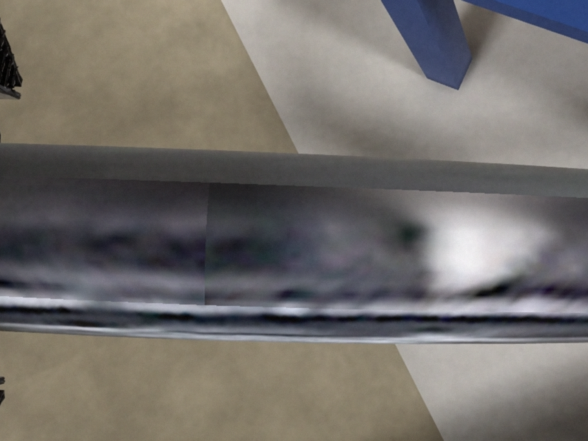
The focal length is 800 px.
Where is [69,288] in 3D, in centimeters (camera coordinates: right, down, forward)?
(-3.2, 1.0, 11.5)

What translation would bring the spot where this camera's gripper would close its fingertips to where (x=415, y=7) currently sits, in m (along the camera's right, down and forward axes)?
(0.149, -0.134, 0.296)

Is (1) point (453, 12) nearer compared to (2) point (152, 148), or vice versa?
(2) point (152, 148)

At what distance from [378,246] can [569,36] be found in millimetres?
340

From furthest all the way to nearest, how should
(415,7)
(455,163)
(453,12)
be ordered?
1. (453,12)
2. (415,7)
3. (455,163)

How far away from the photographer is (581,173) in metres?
0.136

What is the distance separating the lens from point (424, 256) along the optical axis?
0.376ft

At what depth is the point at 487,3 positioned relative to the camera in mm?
419

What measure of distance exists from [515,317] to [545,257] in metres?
0.011

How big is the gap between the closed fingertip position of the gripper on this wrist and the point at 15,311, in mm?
79

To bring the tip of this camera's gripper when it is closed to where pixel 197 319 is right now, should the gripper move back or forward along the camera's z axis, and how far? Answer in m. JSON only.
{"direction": "back", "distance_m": 0.073}

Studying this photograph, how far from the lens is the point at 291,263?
113 millimetres

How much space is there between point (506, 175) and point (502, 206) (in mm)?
10

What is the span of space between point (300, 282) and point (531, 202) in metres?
0.038

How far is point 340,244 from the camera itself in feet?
0.371

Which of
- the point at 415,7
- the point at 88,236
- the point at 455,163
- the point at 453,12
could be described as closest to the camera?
the point at 88,236

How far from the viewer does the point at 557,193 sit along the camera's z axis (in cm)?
12.4

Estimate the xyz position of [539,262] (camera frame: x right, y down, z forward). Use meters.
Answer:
(0.036, 0.006, 0.118)

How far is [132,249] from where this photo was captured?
11.3 cm

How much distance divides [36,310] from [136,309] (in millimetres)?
16

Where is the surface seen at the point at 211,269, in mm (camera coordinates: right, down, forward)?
(-12, 7, 112)

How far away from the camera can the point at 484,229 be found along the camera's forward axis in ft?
0.382

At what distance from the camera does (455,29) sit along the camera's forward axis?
1.950ft

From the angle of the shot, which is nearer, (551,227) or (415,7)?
(551,227)

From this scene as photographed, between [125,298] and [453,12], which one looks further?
[453,12]
